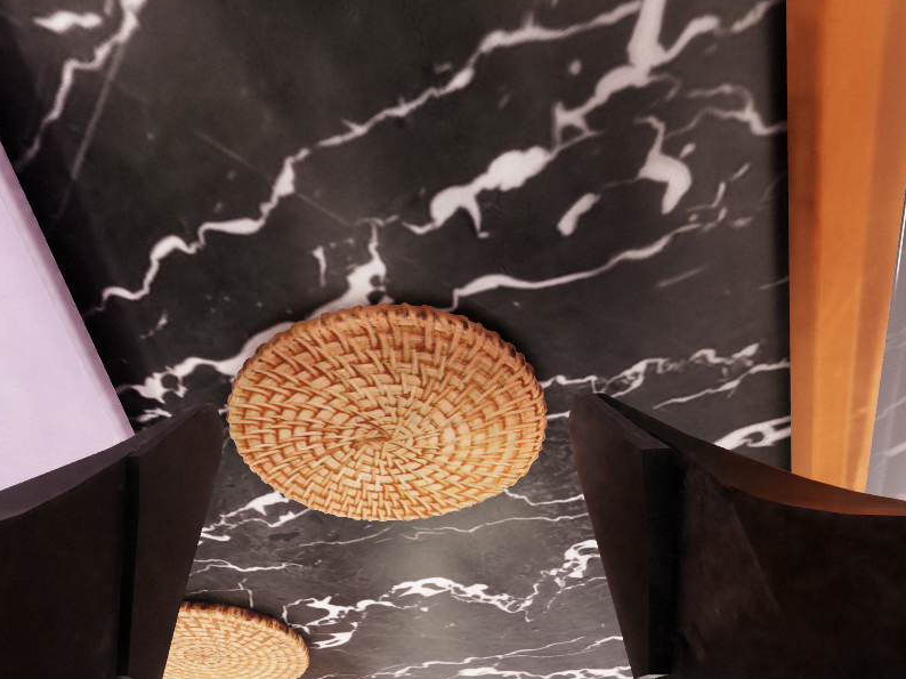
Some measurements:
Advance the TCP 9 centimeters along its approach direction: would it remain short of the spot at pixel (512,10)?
No.
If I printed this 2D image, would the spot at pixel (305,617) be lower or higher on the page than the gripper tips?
The spot at pixel (305,617) is lower in the 2D image.
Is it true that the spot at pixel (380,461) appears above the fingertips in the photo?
No.
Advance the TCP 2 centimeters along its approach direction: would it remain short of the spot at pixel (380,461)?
No.
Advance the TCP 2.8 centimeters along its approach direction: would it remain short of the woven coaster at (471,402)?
No.
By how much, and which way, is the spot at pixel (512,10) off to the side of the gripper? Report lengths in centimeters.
It comes to 2.4 centimeters to the right.
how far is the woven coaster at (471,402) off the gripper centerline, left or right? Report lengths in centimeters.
Best guess: 2.3 centimeters to the right.
